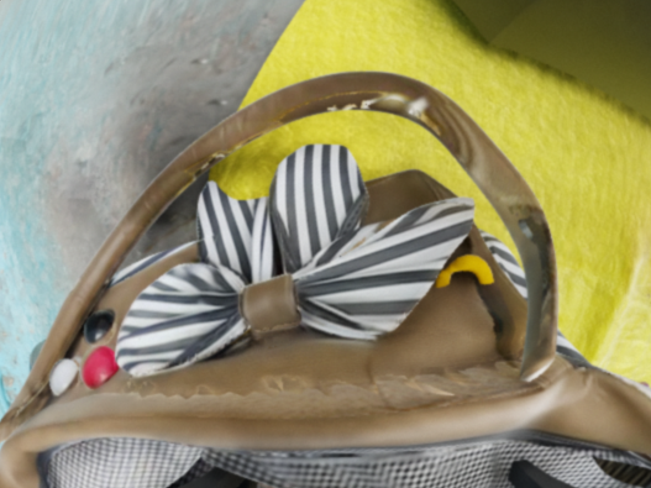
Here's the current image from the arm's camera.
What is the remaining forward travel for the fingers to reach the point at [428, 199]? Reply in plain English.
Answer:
The approach depth from the fingertips to the point at [428, 199] is about 3.2 inches.
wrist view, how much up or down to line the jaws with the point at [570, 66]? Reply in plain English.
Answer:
In the end effector frame, the vertical misalignment between the approach axis and the point at [570, 66] is 7.7 inches up.
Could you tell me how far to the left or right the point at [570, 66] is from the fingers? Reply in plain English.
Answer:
Laterally, the point at [570, 66] lies away from the gripper tips by 5.1 inches to the right.
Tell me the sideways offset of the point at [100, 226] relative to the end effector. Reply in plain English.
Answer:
To be in line with the point at [100, 226], the fingertips should slide 9.2 inches to the left.
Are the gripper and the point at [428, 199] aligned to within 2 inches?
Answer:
no
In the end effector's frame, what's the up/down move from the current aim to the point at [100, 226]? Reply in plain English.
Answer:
The vertical component of the point at [100, 226]'s offset from the gripper axis, in the wrist image, is 3.5 inches up.
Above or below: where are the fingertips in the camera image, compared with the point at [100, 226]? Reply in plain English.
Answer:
The fingertips appear below the point at [100, 226] in the camera image.
